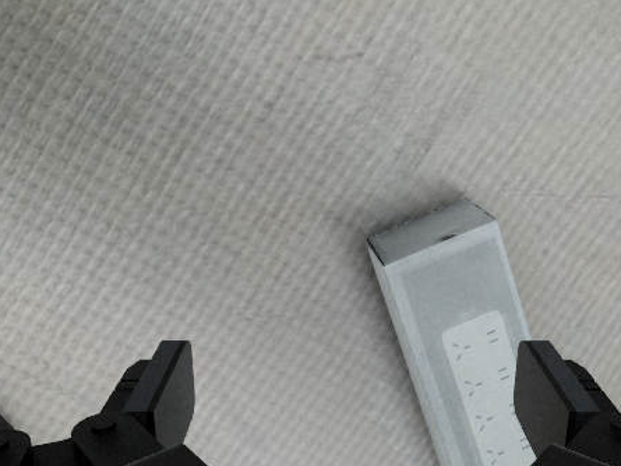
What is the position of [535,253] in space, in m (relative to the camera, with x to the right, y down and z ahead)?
(0.160, 0.014, 0.461)

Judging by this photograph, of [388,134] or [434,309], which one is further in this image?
[388,134]

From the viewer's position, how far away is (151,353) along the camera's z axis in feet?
1.449

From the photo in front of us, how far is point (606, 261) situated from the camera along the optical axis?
1.537 feet

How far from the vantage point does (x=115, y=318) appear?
433mm

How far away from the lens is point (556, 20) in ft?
1.394

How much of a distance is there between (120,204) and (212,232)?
6.0 centimetres

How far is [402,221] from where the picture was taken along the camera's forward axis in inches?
17.42

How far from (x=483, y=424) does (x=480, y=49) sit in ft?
0.789

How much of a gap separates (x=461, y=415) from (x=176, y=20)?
0.298 metres

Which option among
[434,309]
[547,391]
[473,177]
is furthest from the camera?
[473,177]

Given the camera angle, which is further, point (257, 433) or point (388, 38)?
point (257, 433)

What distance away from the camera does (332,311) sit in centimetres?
45.1

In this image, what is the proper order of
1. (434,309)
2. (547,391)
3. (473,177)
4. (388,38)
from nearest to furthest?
(547,391) → (434,309) → (388,38) → (473,177)

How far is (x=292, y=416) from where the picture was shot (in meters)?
0.466

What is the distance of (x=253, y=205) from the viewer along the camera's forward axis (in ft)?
1.405

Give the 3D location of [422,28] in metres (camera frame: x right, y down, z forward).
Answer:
(0.071, -0.129, 0.415)

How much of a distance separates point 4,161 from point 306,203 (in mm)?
185

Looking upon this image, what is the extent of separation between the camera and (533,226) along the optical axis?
455 mm

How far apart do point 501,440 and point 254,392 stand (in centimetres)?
17.0

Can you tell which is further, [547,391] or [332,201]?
[332,201]

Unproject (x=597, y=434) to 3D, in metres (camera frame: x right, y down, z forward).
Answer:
(0.055, 0.038, 0.122)

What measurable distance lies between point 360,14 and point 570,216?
0.662ft
